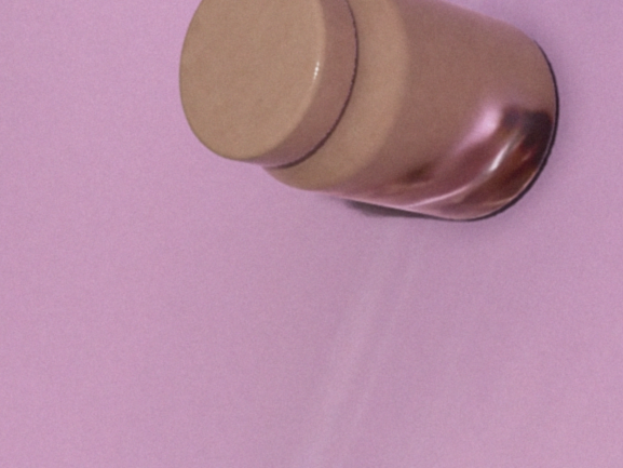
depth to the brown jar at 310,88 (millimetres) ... 457
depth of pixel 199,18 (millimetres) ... 488
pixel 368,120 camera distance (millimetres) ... 472
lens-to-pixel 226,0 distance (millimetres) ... 482
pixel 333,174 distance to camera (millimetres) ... 481
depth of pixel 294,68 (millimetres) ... 461
